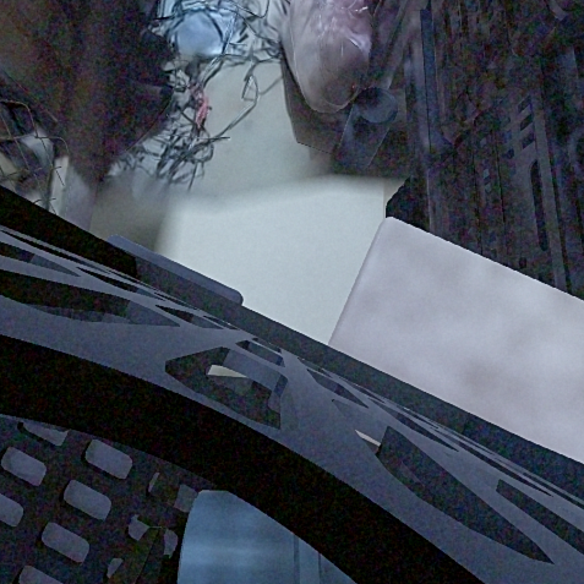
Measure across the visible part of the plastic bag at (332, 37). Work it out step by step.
Actual span ≈ 19.0 cm
Edges: (291, 40), (373, 35)
Span in pixels = sqrt((373 - 291)^2 + (40 - 35)^2) = 82 px
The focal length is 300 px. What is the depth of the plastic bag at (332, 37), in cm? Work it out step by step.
Distance from the camera = focal length * actual span / span in pixels = 300 * 19.0 / 82 = 69.5 cm
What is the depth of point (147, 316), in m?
0.05
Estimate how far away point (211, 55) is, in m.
0.81
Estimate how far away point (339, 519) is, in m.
0.02
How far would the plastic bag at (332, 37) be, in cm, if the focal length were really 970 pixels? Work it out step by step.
Distance from the camera = focal length * actual span / span in pixels = 970 * 19.0 / 82 = 224.8 cm
